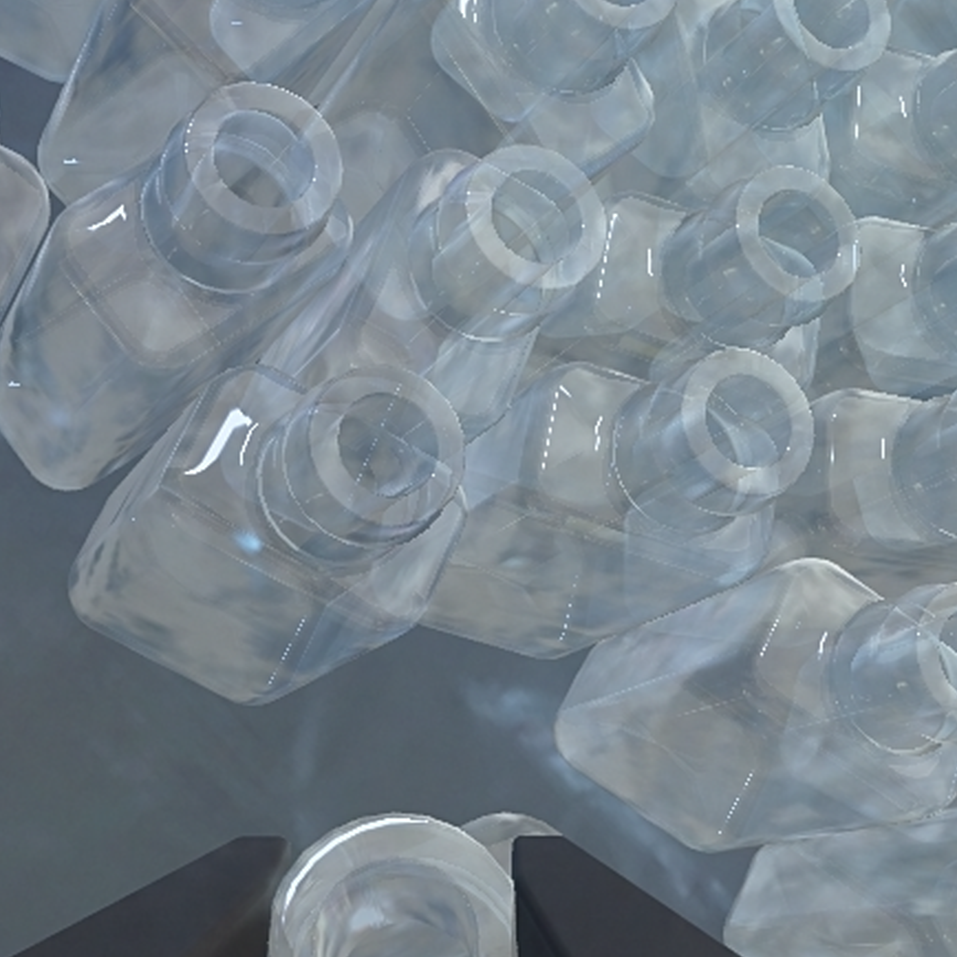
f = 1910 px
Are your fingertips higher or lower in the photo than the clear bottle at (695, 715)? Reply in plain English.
In the photo, the fingertips appear lower than the clear bottle at (695, 715).
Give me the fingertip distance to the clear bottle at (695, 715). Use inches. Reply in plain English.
The clear bottle at (695, 715) lies roughly 4.2 in from the fingertips.
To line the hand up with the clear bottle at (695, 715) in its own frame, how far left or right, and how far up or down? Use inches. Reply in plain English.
The sideways and vertical offset from the gripper's axis to the clear bottle at (695, 715) is 1.3 in right and 1.5 in down.
